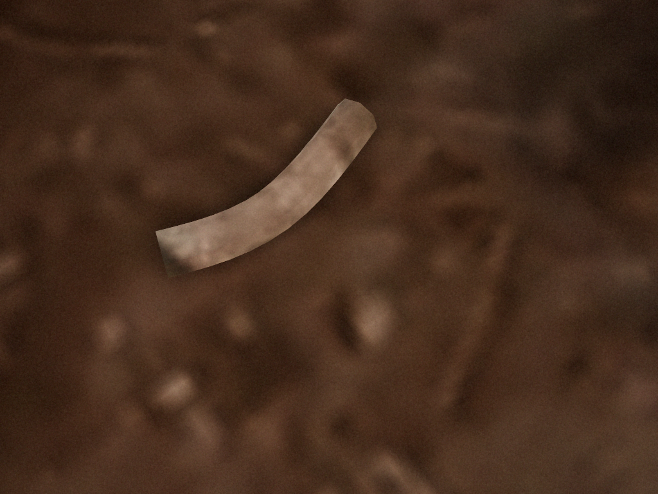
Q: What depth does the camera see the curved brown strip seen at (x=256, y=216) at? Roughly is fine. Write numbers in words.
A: Twenty centimetres
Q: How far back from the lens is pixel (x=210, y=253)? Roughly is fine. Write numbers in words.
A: Twenty centimetres
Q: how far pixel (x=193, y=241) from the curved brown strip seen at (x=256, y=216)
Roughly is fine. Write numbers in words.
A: Two centimetres
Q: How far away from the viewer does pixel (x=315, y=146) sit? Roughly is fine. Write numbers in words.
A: Twenty-one centimetres
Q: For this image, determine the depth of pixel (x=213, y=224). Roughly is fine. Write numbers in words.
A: Twenty centimetres
